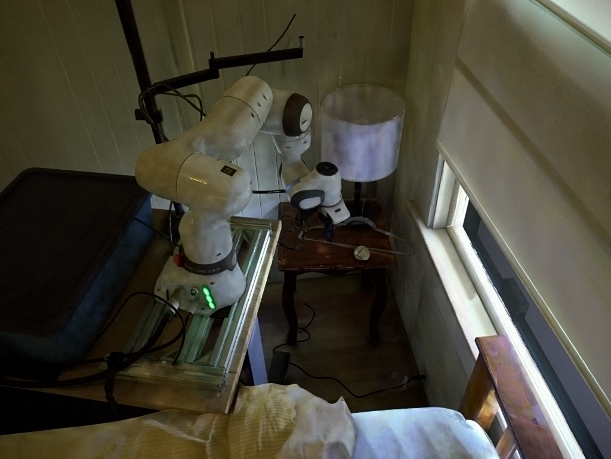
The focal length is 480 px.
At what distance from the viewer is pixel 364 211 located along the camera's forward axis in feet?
6.130

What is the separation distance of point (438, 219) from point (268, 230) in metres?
0.563

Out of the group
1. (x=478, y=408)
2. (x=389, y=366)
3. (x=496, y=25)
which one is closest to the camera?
(x=496, y=25)

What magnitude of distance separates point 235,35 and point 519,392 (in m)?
1.283

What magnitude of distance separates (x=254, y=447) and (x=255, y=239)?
56.4cm

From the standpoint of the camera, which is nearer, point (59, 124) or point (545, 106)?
point (545, 106)

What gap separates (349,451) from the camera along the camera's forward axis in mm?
931

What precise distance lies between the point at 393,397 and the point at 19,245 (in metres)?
1.400

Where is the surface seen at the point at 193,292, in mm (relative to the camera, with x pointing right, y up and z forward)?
(-254, -143, 1094)

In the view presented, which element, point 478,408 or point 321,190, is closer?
point 478,408

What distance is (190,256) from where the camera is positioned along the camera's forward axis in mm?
1066

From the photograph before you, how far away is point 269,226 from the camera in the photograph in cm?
137.2

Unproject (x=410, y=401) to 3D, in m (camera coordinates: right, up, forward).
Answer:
(0.405, -0.665, 1.860)

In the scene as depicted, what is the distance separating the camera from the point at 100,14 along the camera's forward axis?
1454mm

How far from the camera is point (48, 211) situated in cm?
122.7

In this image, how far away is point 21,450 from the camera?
957mm

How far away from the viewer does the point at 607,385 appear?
75.2cm
